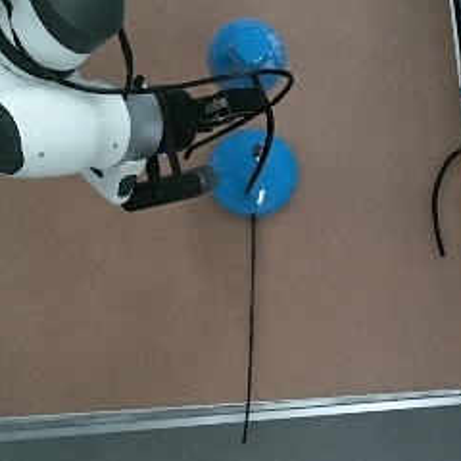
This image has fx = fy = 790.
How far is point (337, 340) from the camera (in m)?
1.254
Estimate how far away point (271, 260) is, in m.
1.281
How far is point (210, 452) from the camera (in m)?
1.939
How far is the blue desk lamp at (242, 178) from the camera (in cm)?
129.9
